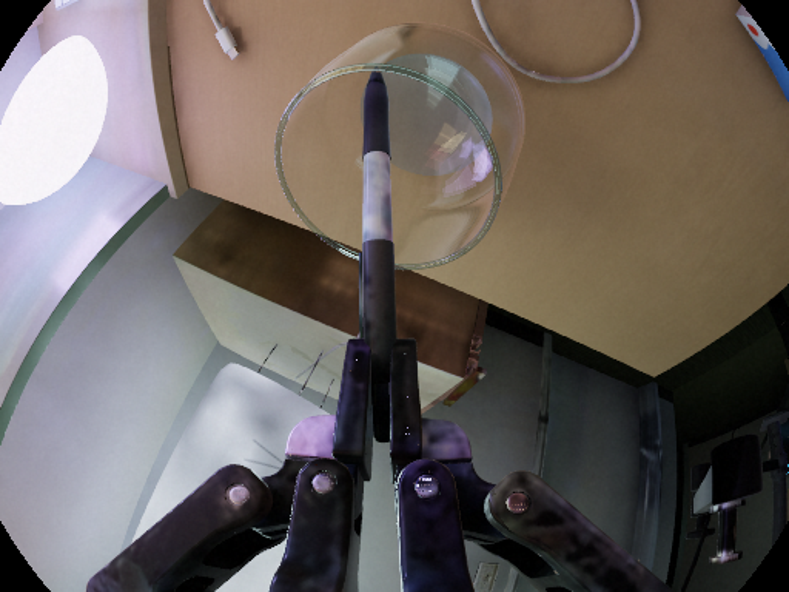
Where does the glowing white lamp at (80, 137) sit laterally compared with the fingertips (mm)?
228 millimeters to the left
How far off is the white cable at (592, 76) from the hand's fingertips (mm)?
164 millimeters
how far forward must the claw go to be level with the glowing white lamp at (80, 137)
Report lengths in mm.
107 millimeters
